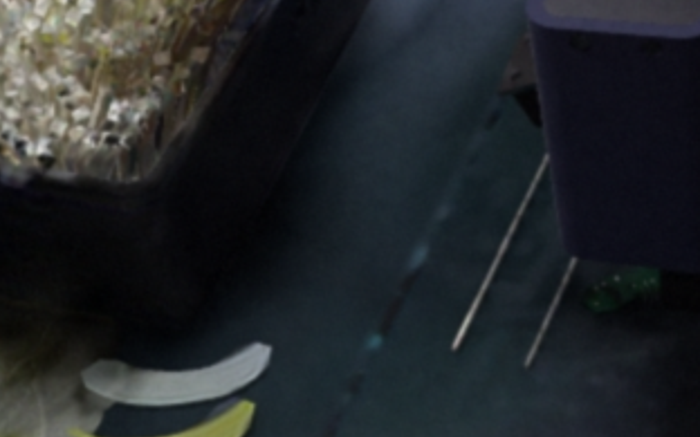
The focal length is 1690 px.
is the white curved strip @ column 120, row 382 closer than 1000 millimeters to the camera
yes
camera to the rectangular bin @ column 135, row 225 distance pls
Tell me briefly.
Maybe 552 millimeters.
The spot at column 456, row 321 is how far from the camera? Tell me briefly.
570 millimeters from the camera.
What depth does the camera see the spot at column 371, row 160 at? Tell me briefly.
Looks like 631 millimeters.
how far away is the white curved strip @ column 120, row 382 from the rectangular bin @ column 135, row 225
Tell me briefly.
The distance is about 60 millimeters.
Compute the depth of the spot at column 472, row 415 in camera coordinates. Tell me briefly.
Maybe 542 millimeters.
